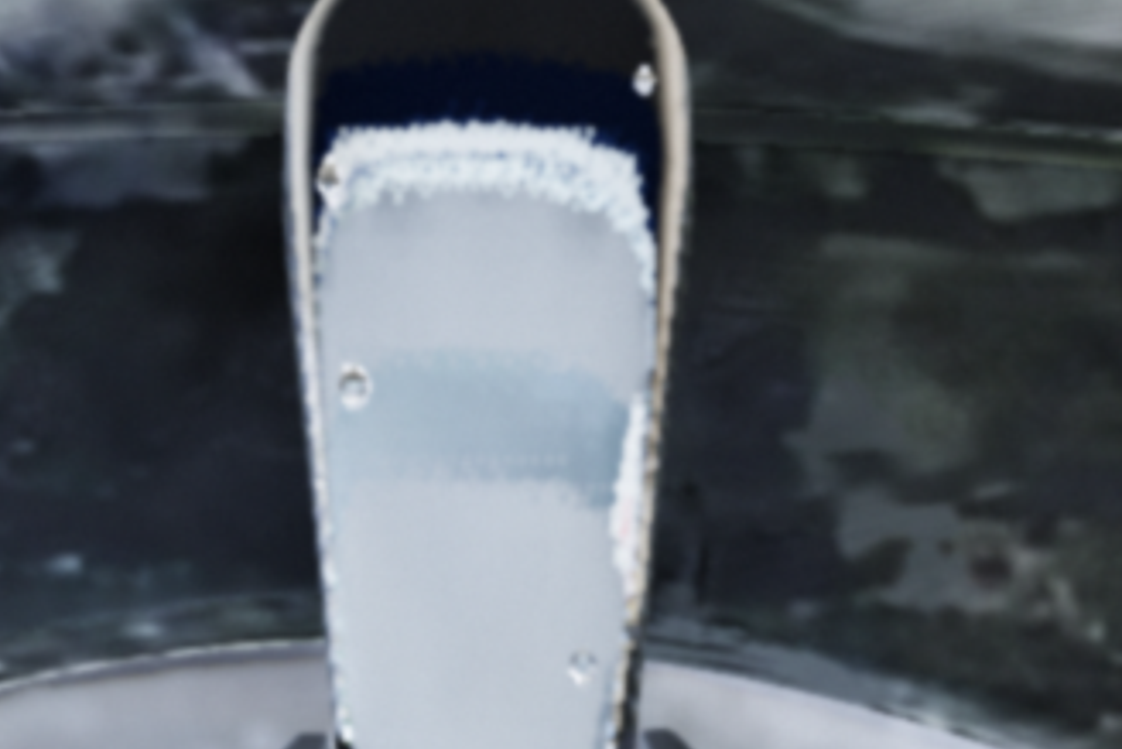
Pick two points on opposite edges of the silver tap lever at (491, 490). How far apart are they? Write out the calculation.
Actual span ≈ 3.4 cm
Opposite edges: (311, 490), (659, 490)
Span in pixels = 659 − 311 = 348 px
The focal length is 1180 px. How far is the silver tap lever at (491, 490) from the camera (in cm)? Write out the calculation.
Depth = focal length × actual span ÷ span in pixels = 1180 × 3.4 ÷ 348 = 11.5 cm
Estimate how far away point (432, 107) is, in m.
0.128
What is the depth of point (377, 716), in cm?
10.2
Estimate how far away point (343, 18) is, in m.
0.133
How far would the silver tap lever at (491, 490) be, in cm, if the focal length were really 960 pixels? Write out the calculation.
Depth = focal length × actual span ÷ span in pixels = 960 × 3.4 ÷ 348 = 9.4 cm
